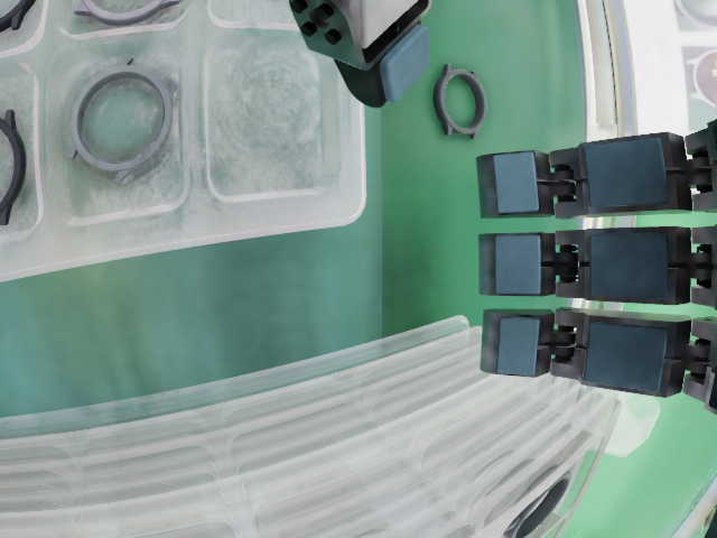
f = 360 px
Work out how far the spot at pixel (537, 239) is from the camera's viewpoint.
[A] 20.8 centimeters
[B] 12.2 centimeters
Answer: B
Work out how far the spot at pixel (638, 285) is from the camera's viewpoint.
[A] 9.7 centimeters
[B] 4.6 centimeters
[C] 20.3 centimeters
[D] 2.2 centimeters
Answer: A
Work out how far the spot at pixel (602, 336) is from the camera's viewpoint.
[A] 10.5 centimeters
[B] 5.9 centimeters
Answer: A
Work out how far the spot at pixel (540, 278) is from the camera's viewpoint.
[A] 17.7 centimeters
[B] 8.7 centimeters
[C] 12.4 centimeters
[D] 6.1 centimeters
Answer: C
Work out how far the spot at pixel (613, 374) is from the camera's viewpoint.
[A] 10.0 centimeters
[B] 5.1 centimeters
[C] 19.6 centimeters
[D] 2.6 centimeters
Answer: A
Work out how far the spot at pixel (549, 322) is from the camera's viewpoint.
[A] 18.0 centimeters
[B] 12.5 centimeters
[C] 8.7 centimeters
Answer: B
